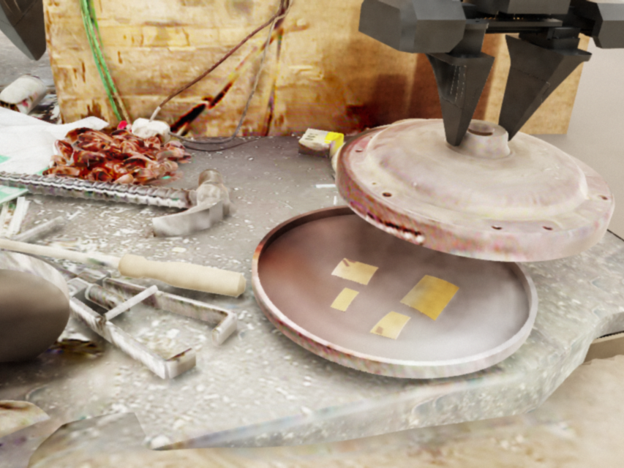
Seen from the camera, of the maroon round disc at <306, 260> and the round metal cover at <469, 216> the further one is the maroon round disc.
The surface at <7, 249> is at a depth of 43 centimeters.
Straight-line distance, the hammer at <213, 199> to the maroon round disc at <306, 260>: 11 centimeters.
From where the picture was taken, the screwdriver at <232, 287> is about 41 centimeters away.
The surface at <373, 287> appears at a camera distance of 44 centimeters.
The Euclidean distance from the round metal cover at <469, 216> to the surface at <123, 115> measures 42 centimeters.
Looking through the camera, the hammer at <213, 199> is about 51 centimeters away.
